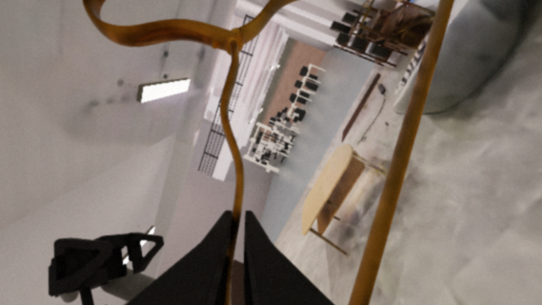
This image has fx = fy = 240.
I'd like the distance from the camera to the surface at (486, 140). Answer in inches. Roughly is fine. 57
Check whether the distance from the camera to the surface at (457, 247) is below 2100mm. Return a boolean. True
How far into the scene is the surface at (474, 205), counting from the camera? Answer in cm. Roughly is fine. 132
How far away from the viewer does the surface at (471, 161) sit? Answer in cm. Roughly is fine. 146
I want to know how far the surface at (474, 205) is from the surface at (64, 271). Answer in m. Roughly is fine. 1.66
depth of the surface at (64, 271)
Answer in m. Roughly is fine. 0.27
